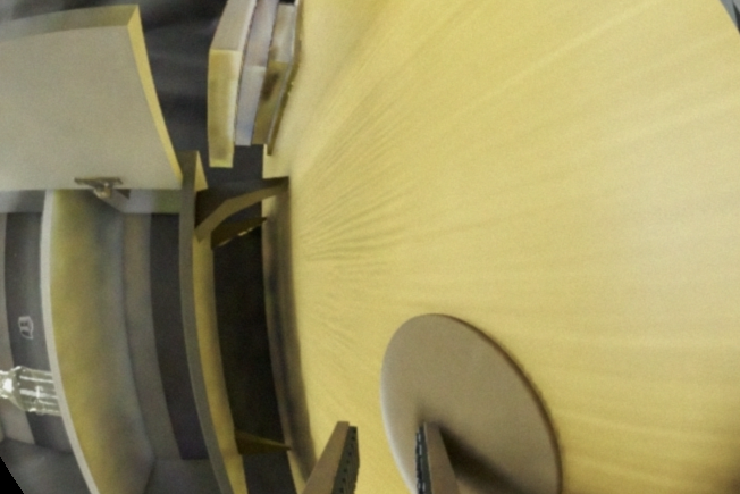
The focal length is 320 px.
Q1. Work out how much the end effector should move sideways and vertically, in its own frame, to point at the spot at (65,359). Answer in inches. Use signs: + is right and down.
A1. -15.0, 2.9

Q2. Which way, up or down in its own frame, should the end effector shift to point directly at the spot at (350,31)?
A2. up

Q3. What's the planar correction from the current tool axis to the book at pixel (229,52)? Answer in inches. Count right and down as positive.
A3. -7.4, -10.9

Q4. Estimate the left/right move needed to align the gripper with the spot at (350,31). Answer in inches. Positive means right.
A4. -1.2

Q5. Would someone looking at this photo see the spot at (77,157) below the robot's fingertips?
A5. no

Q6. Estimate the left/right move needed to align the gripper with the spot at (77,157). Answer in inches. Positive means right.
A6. -10.6

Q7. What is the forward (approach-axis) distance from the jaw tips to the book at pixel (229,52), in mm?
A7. 189

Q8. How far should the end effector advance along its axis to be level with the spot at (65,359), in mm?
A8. 103

